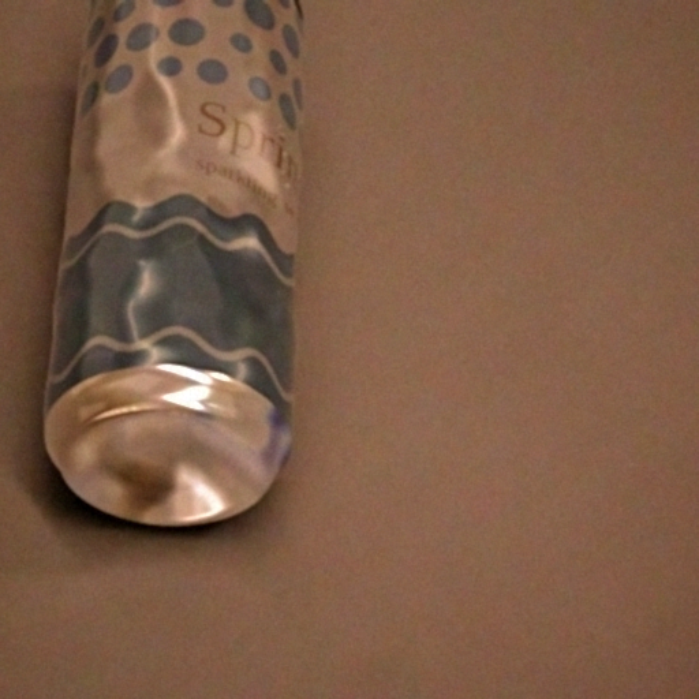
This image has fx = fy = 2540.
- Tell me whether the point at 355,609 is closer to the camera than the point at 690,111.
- Yes
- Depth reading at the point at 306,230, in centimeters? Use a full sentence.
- From the lens, the point at 306,230 is about 61.3 cm away.
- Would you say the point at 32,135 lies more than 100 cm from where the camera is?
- No
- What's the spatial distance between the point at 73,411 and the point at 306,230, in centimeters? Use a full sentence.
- Measured point to point, the point at 73,411 and the point at 306,230 are 10.8 cm apart.
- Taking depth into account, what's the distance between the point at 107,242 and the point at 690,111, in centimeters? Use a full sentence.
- The distance from the point at 107,242 to the point at 690,111 is 17.8 cm.
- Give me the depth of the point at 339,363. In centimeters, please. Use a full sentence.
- The distance from the camera to the point at 339,363 is 59.0 cm.
